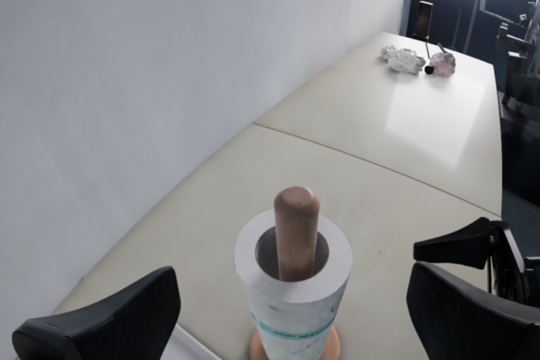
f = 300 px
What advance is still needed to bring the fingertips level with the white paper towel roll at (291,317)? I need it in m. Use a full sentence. Only counting the approach direction, the white paper towel roll at (291,317) is forward of the fingertip plane by 0.056 m.
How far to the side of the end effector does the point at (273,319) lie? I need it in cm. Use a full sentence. In the left-right direction, the point at (273,319) is displaced from the claw by 1.4 cm to the left.
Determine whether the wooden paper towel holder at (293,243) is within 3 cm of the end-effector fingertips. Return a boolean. false
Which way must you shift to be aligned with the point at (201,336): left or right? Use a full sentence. With the gripper as reference, the point at (201,336) sits to the left.
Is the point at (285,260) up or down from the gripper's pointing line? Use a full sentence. In the gripper frame, the vertical direction toward the point at (285,260) is down.
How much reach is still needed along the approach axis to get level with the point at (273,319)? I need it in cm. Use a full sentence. In the pointing direction, the distance still to close between the jaws and the point at (273,319) is 6.5 cm.
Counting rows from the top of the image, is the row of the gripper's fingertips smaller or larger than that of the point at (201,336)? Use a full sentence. The row number is smaller for the gripper's fingertips.
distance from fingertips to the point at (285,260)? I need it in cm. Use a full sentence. The separation between the fingertips and the point at (285,260) measures 7.1 cm.
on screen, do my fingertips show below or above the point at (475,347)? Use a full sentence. In the image, the fingertips are above the point at (475,347).
